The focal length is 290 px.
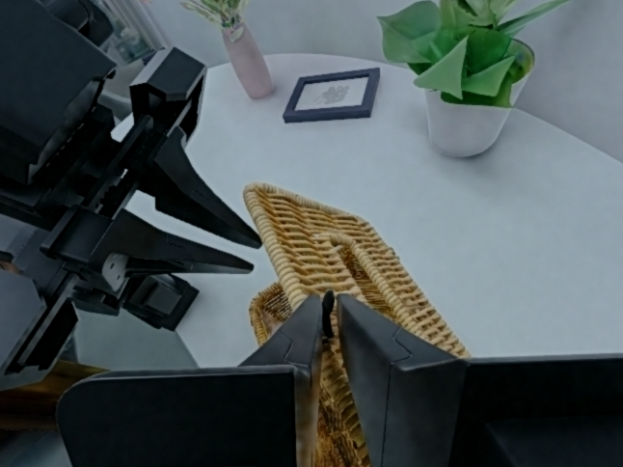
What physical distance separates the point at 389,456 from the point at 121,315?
1663 millimetres

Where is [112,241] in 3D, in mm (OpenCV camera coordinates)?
(-87, 4, 129)

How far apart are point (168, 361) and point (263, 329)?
46.30 inches

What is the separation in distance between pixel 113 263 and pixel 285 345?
0.12 m

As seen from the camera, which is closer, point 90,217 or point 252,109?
point 90,217

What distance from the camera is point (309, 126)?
52.1 centimetres

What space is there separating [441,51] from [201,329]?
1.361 ft

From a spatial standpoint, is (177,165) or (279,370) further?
(177,165)

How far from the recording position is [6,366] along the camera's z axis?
0.336ft

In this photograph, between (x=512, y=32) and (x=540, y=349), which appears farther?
(x=512, y=32)

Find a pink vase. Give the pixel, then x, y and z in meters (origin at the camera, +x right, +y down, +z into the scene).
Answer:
(242, 60), at (-0.123, -0.309, 0.548)

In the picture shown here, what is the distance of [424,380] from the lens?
1.76 inches

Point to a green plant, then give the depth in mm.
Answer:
[449,66], 265 mm

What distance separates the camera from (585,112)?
362 millimetres

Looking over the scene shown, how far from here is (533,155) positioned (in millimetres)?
366

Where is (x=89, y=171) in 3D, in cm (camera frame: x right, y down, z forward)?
(-11.7, -3.2, 15.8)

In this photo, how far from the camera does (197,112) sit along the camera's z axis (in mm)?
212

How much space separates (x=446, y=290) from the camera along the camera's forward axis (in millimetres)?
306

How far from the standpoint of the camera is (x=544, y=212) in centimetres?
32.3
